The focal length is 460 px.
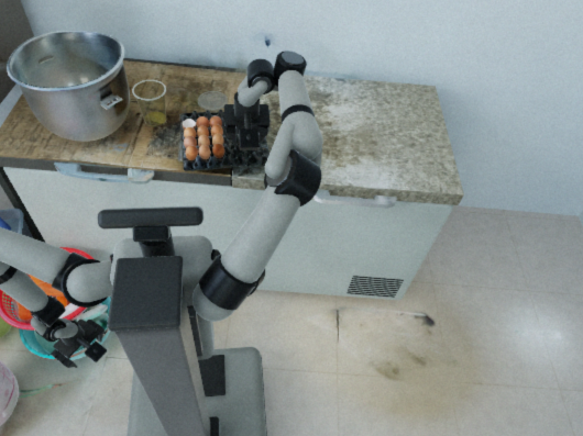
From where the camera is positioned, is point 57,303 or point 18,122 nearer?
point 57,303

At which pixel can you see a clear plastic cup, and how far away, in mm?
(154, 113), 1572 mm

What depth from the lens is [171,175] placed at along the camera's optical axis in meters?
1.529

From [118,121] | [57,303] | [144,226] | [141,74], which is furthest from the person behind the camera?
[141,74]

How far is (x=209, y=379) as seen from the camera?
167.9 centimetres

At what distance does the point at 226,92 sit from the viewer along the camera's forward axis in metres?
1.780

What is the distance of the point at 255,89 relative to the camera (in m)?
0.958

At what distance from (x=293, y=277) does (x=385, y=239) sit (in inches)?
18.16

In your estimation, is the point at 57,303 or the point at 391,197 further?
the point at 391,197

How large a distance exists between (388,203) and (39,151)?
1.158 meters

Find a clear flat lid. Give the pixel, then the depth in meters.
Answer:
[212,98], 1.750 meters

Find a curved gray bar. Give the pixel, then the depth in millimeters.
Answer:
[77,171], 1487 millimeters

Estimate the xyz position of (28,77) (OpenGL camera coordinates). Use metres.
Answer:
(-0.823, 0.440, -1.449)

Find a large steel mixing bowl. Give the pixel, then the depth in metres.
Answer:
(86, 107), 1.361 metres

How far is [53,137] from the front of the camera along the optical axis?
155.5 cm

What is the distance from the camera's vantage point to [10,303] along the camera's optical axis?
1.745 m

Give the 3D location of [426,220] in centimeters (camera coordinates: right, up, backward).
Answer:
(48.5, -0.8, -166.9)

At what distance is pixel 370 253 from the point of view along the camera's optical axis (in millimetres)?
1847

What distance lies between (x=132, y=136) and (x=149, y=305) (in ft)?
3.307

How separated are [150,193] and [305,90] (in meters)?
0.900

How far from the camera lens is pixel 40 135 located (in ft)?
5.108
